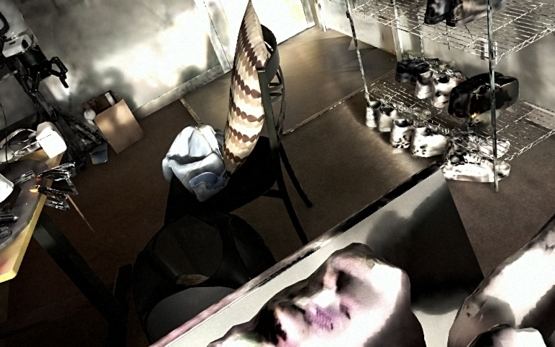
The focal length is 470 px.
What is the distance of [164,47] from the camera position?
3423 mm

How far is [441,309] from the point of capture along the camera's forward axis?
3.402 feet

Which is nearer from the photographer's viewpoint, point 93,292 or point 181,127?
point 93,292

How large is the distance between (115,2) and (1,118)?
1.070m

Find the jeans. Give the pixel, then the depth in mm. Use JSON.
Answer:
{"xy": [199, 147], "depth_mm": 1706}

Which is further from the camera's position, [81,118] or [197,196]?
[81,118]

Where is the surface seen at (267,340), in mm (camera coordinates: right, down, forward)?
(-16, 278, 785)

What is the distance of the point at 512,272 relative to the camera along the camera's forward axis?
720 mm

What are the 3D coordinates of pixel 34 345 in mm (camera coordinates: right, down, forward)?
(-1062, 752, 2066)

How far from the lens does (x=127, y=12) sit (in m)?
3.207

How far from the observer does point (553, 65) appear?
1.971 metres

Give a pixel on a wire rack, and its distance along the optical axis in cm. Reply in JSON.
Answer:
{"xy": [490, 58], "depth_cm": 157.8}

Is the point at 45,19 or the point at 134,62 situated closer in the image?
the point at 45,19

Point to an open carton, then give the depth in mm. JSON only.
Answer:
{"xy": [118, 137], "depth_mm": 3198}

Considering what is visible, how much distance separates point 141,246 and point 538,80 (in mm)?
2012

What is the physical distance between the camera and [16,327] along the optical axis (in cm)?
202.3

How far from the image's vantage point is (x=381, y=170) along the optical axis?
2.261 metres

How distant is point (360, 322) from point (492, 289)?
0.207 meters

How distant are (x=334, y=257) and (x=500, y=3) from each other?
147.0 cm

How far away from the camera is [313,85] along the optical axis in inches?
123.00
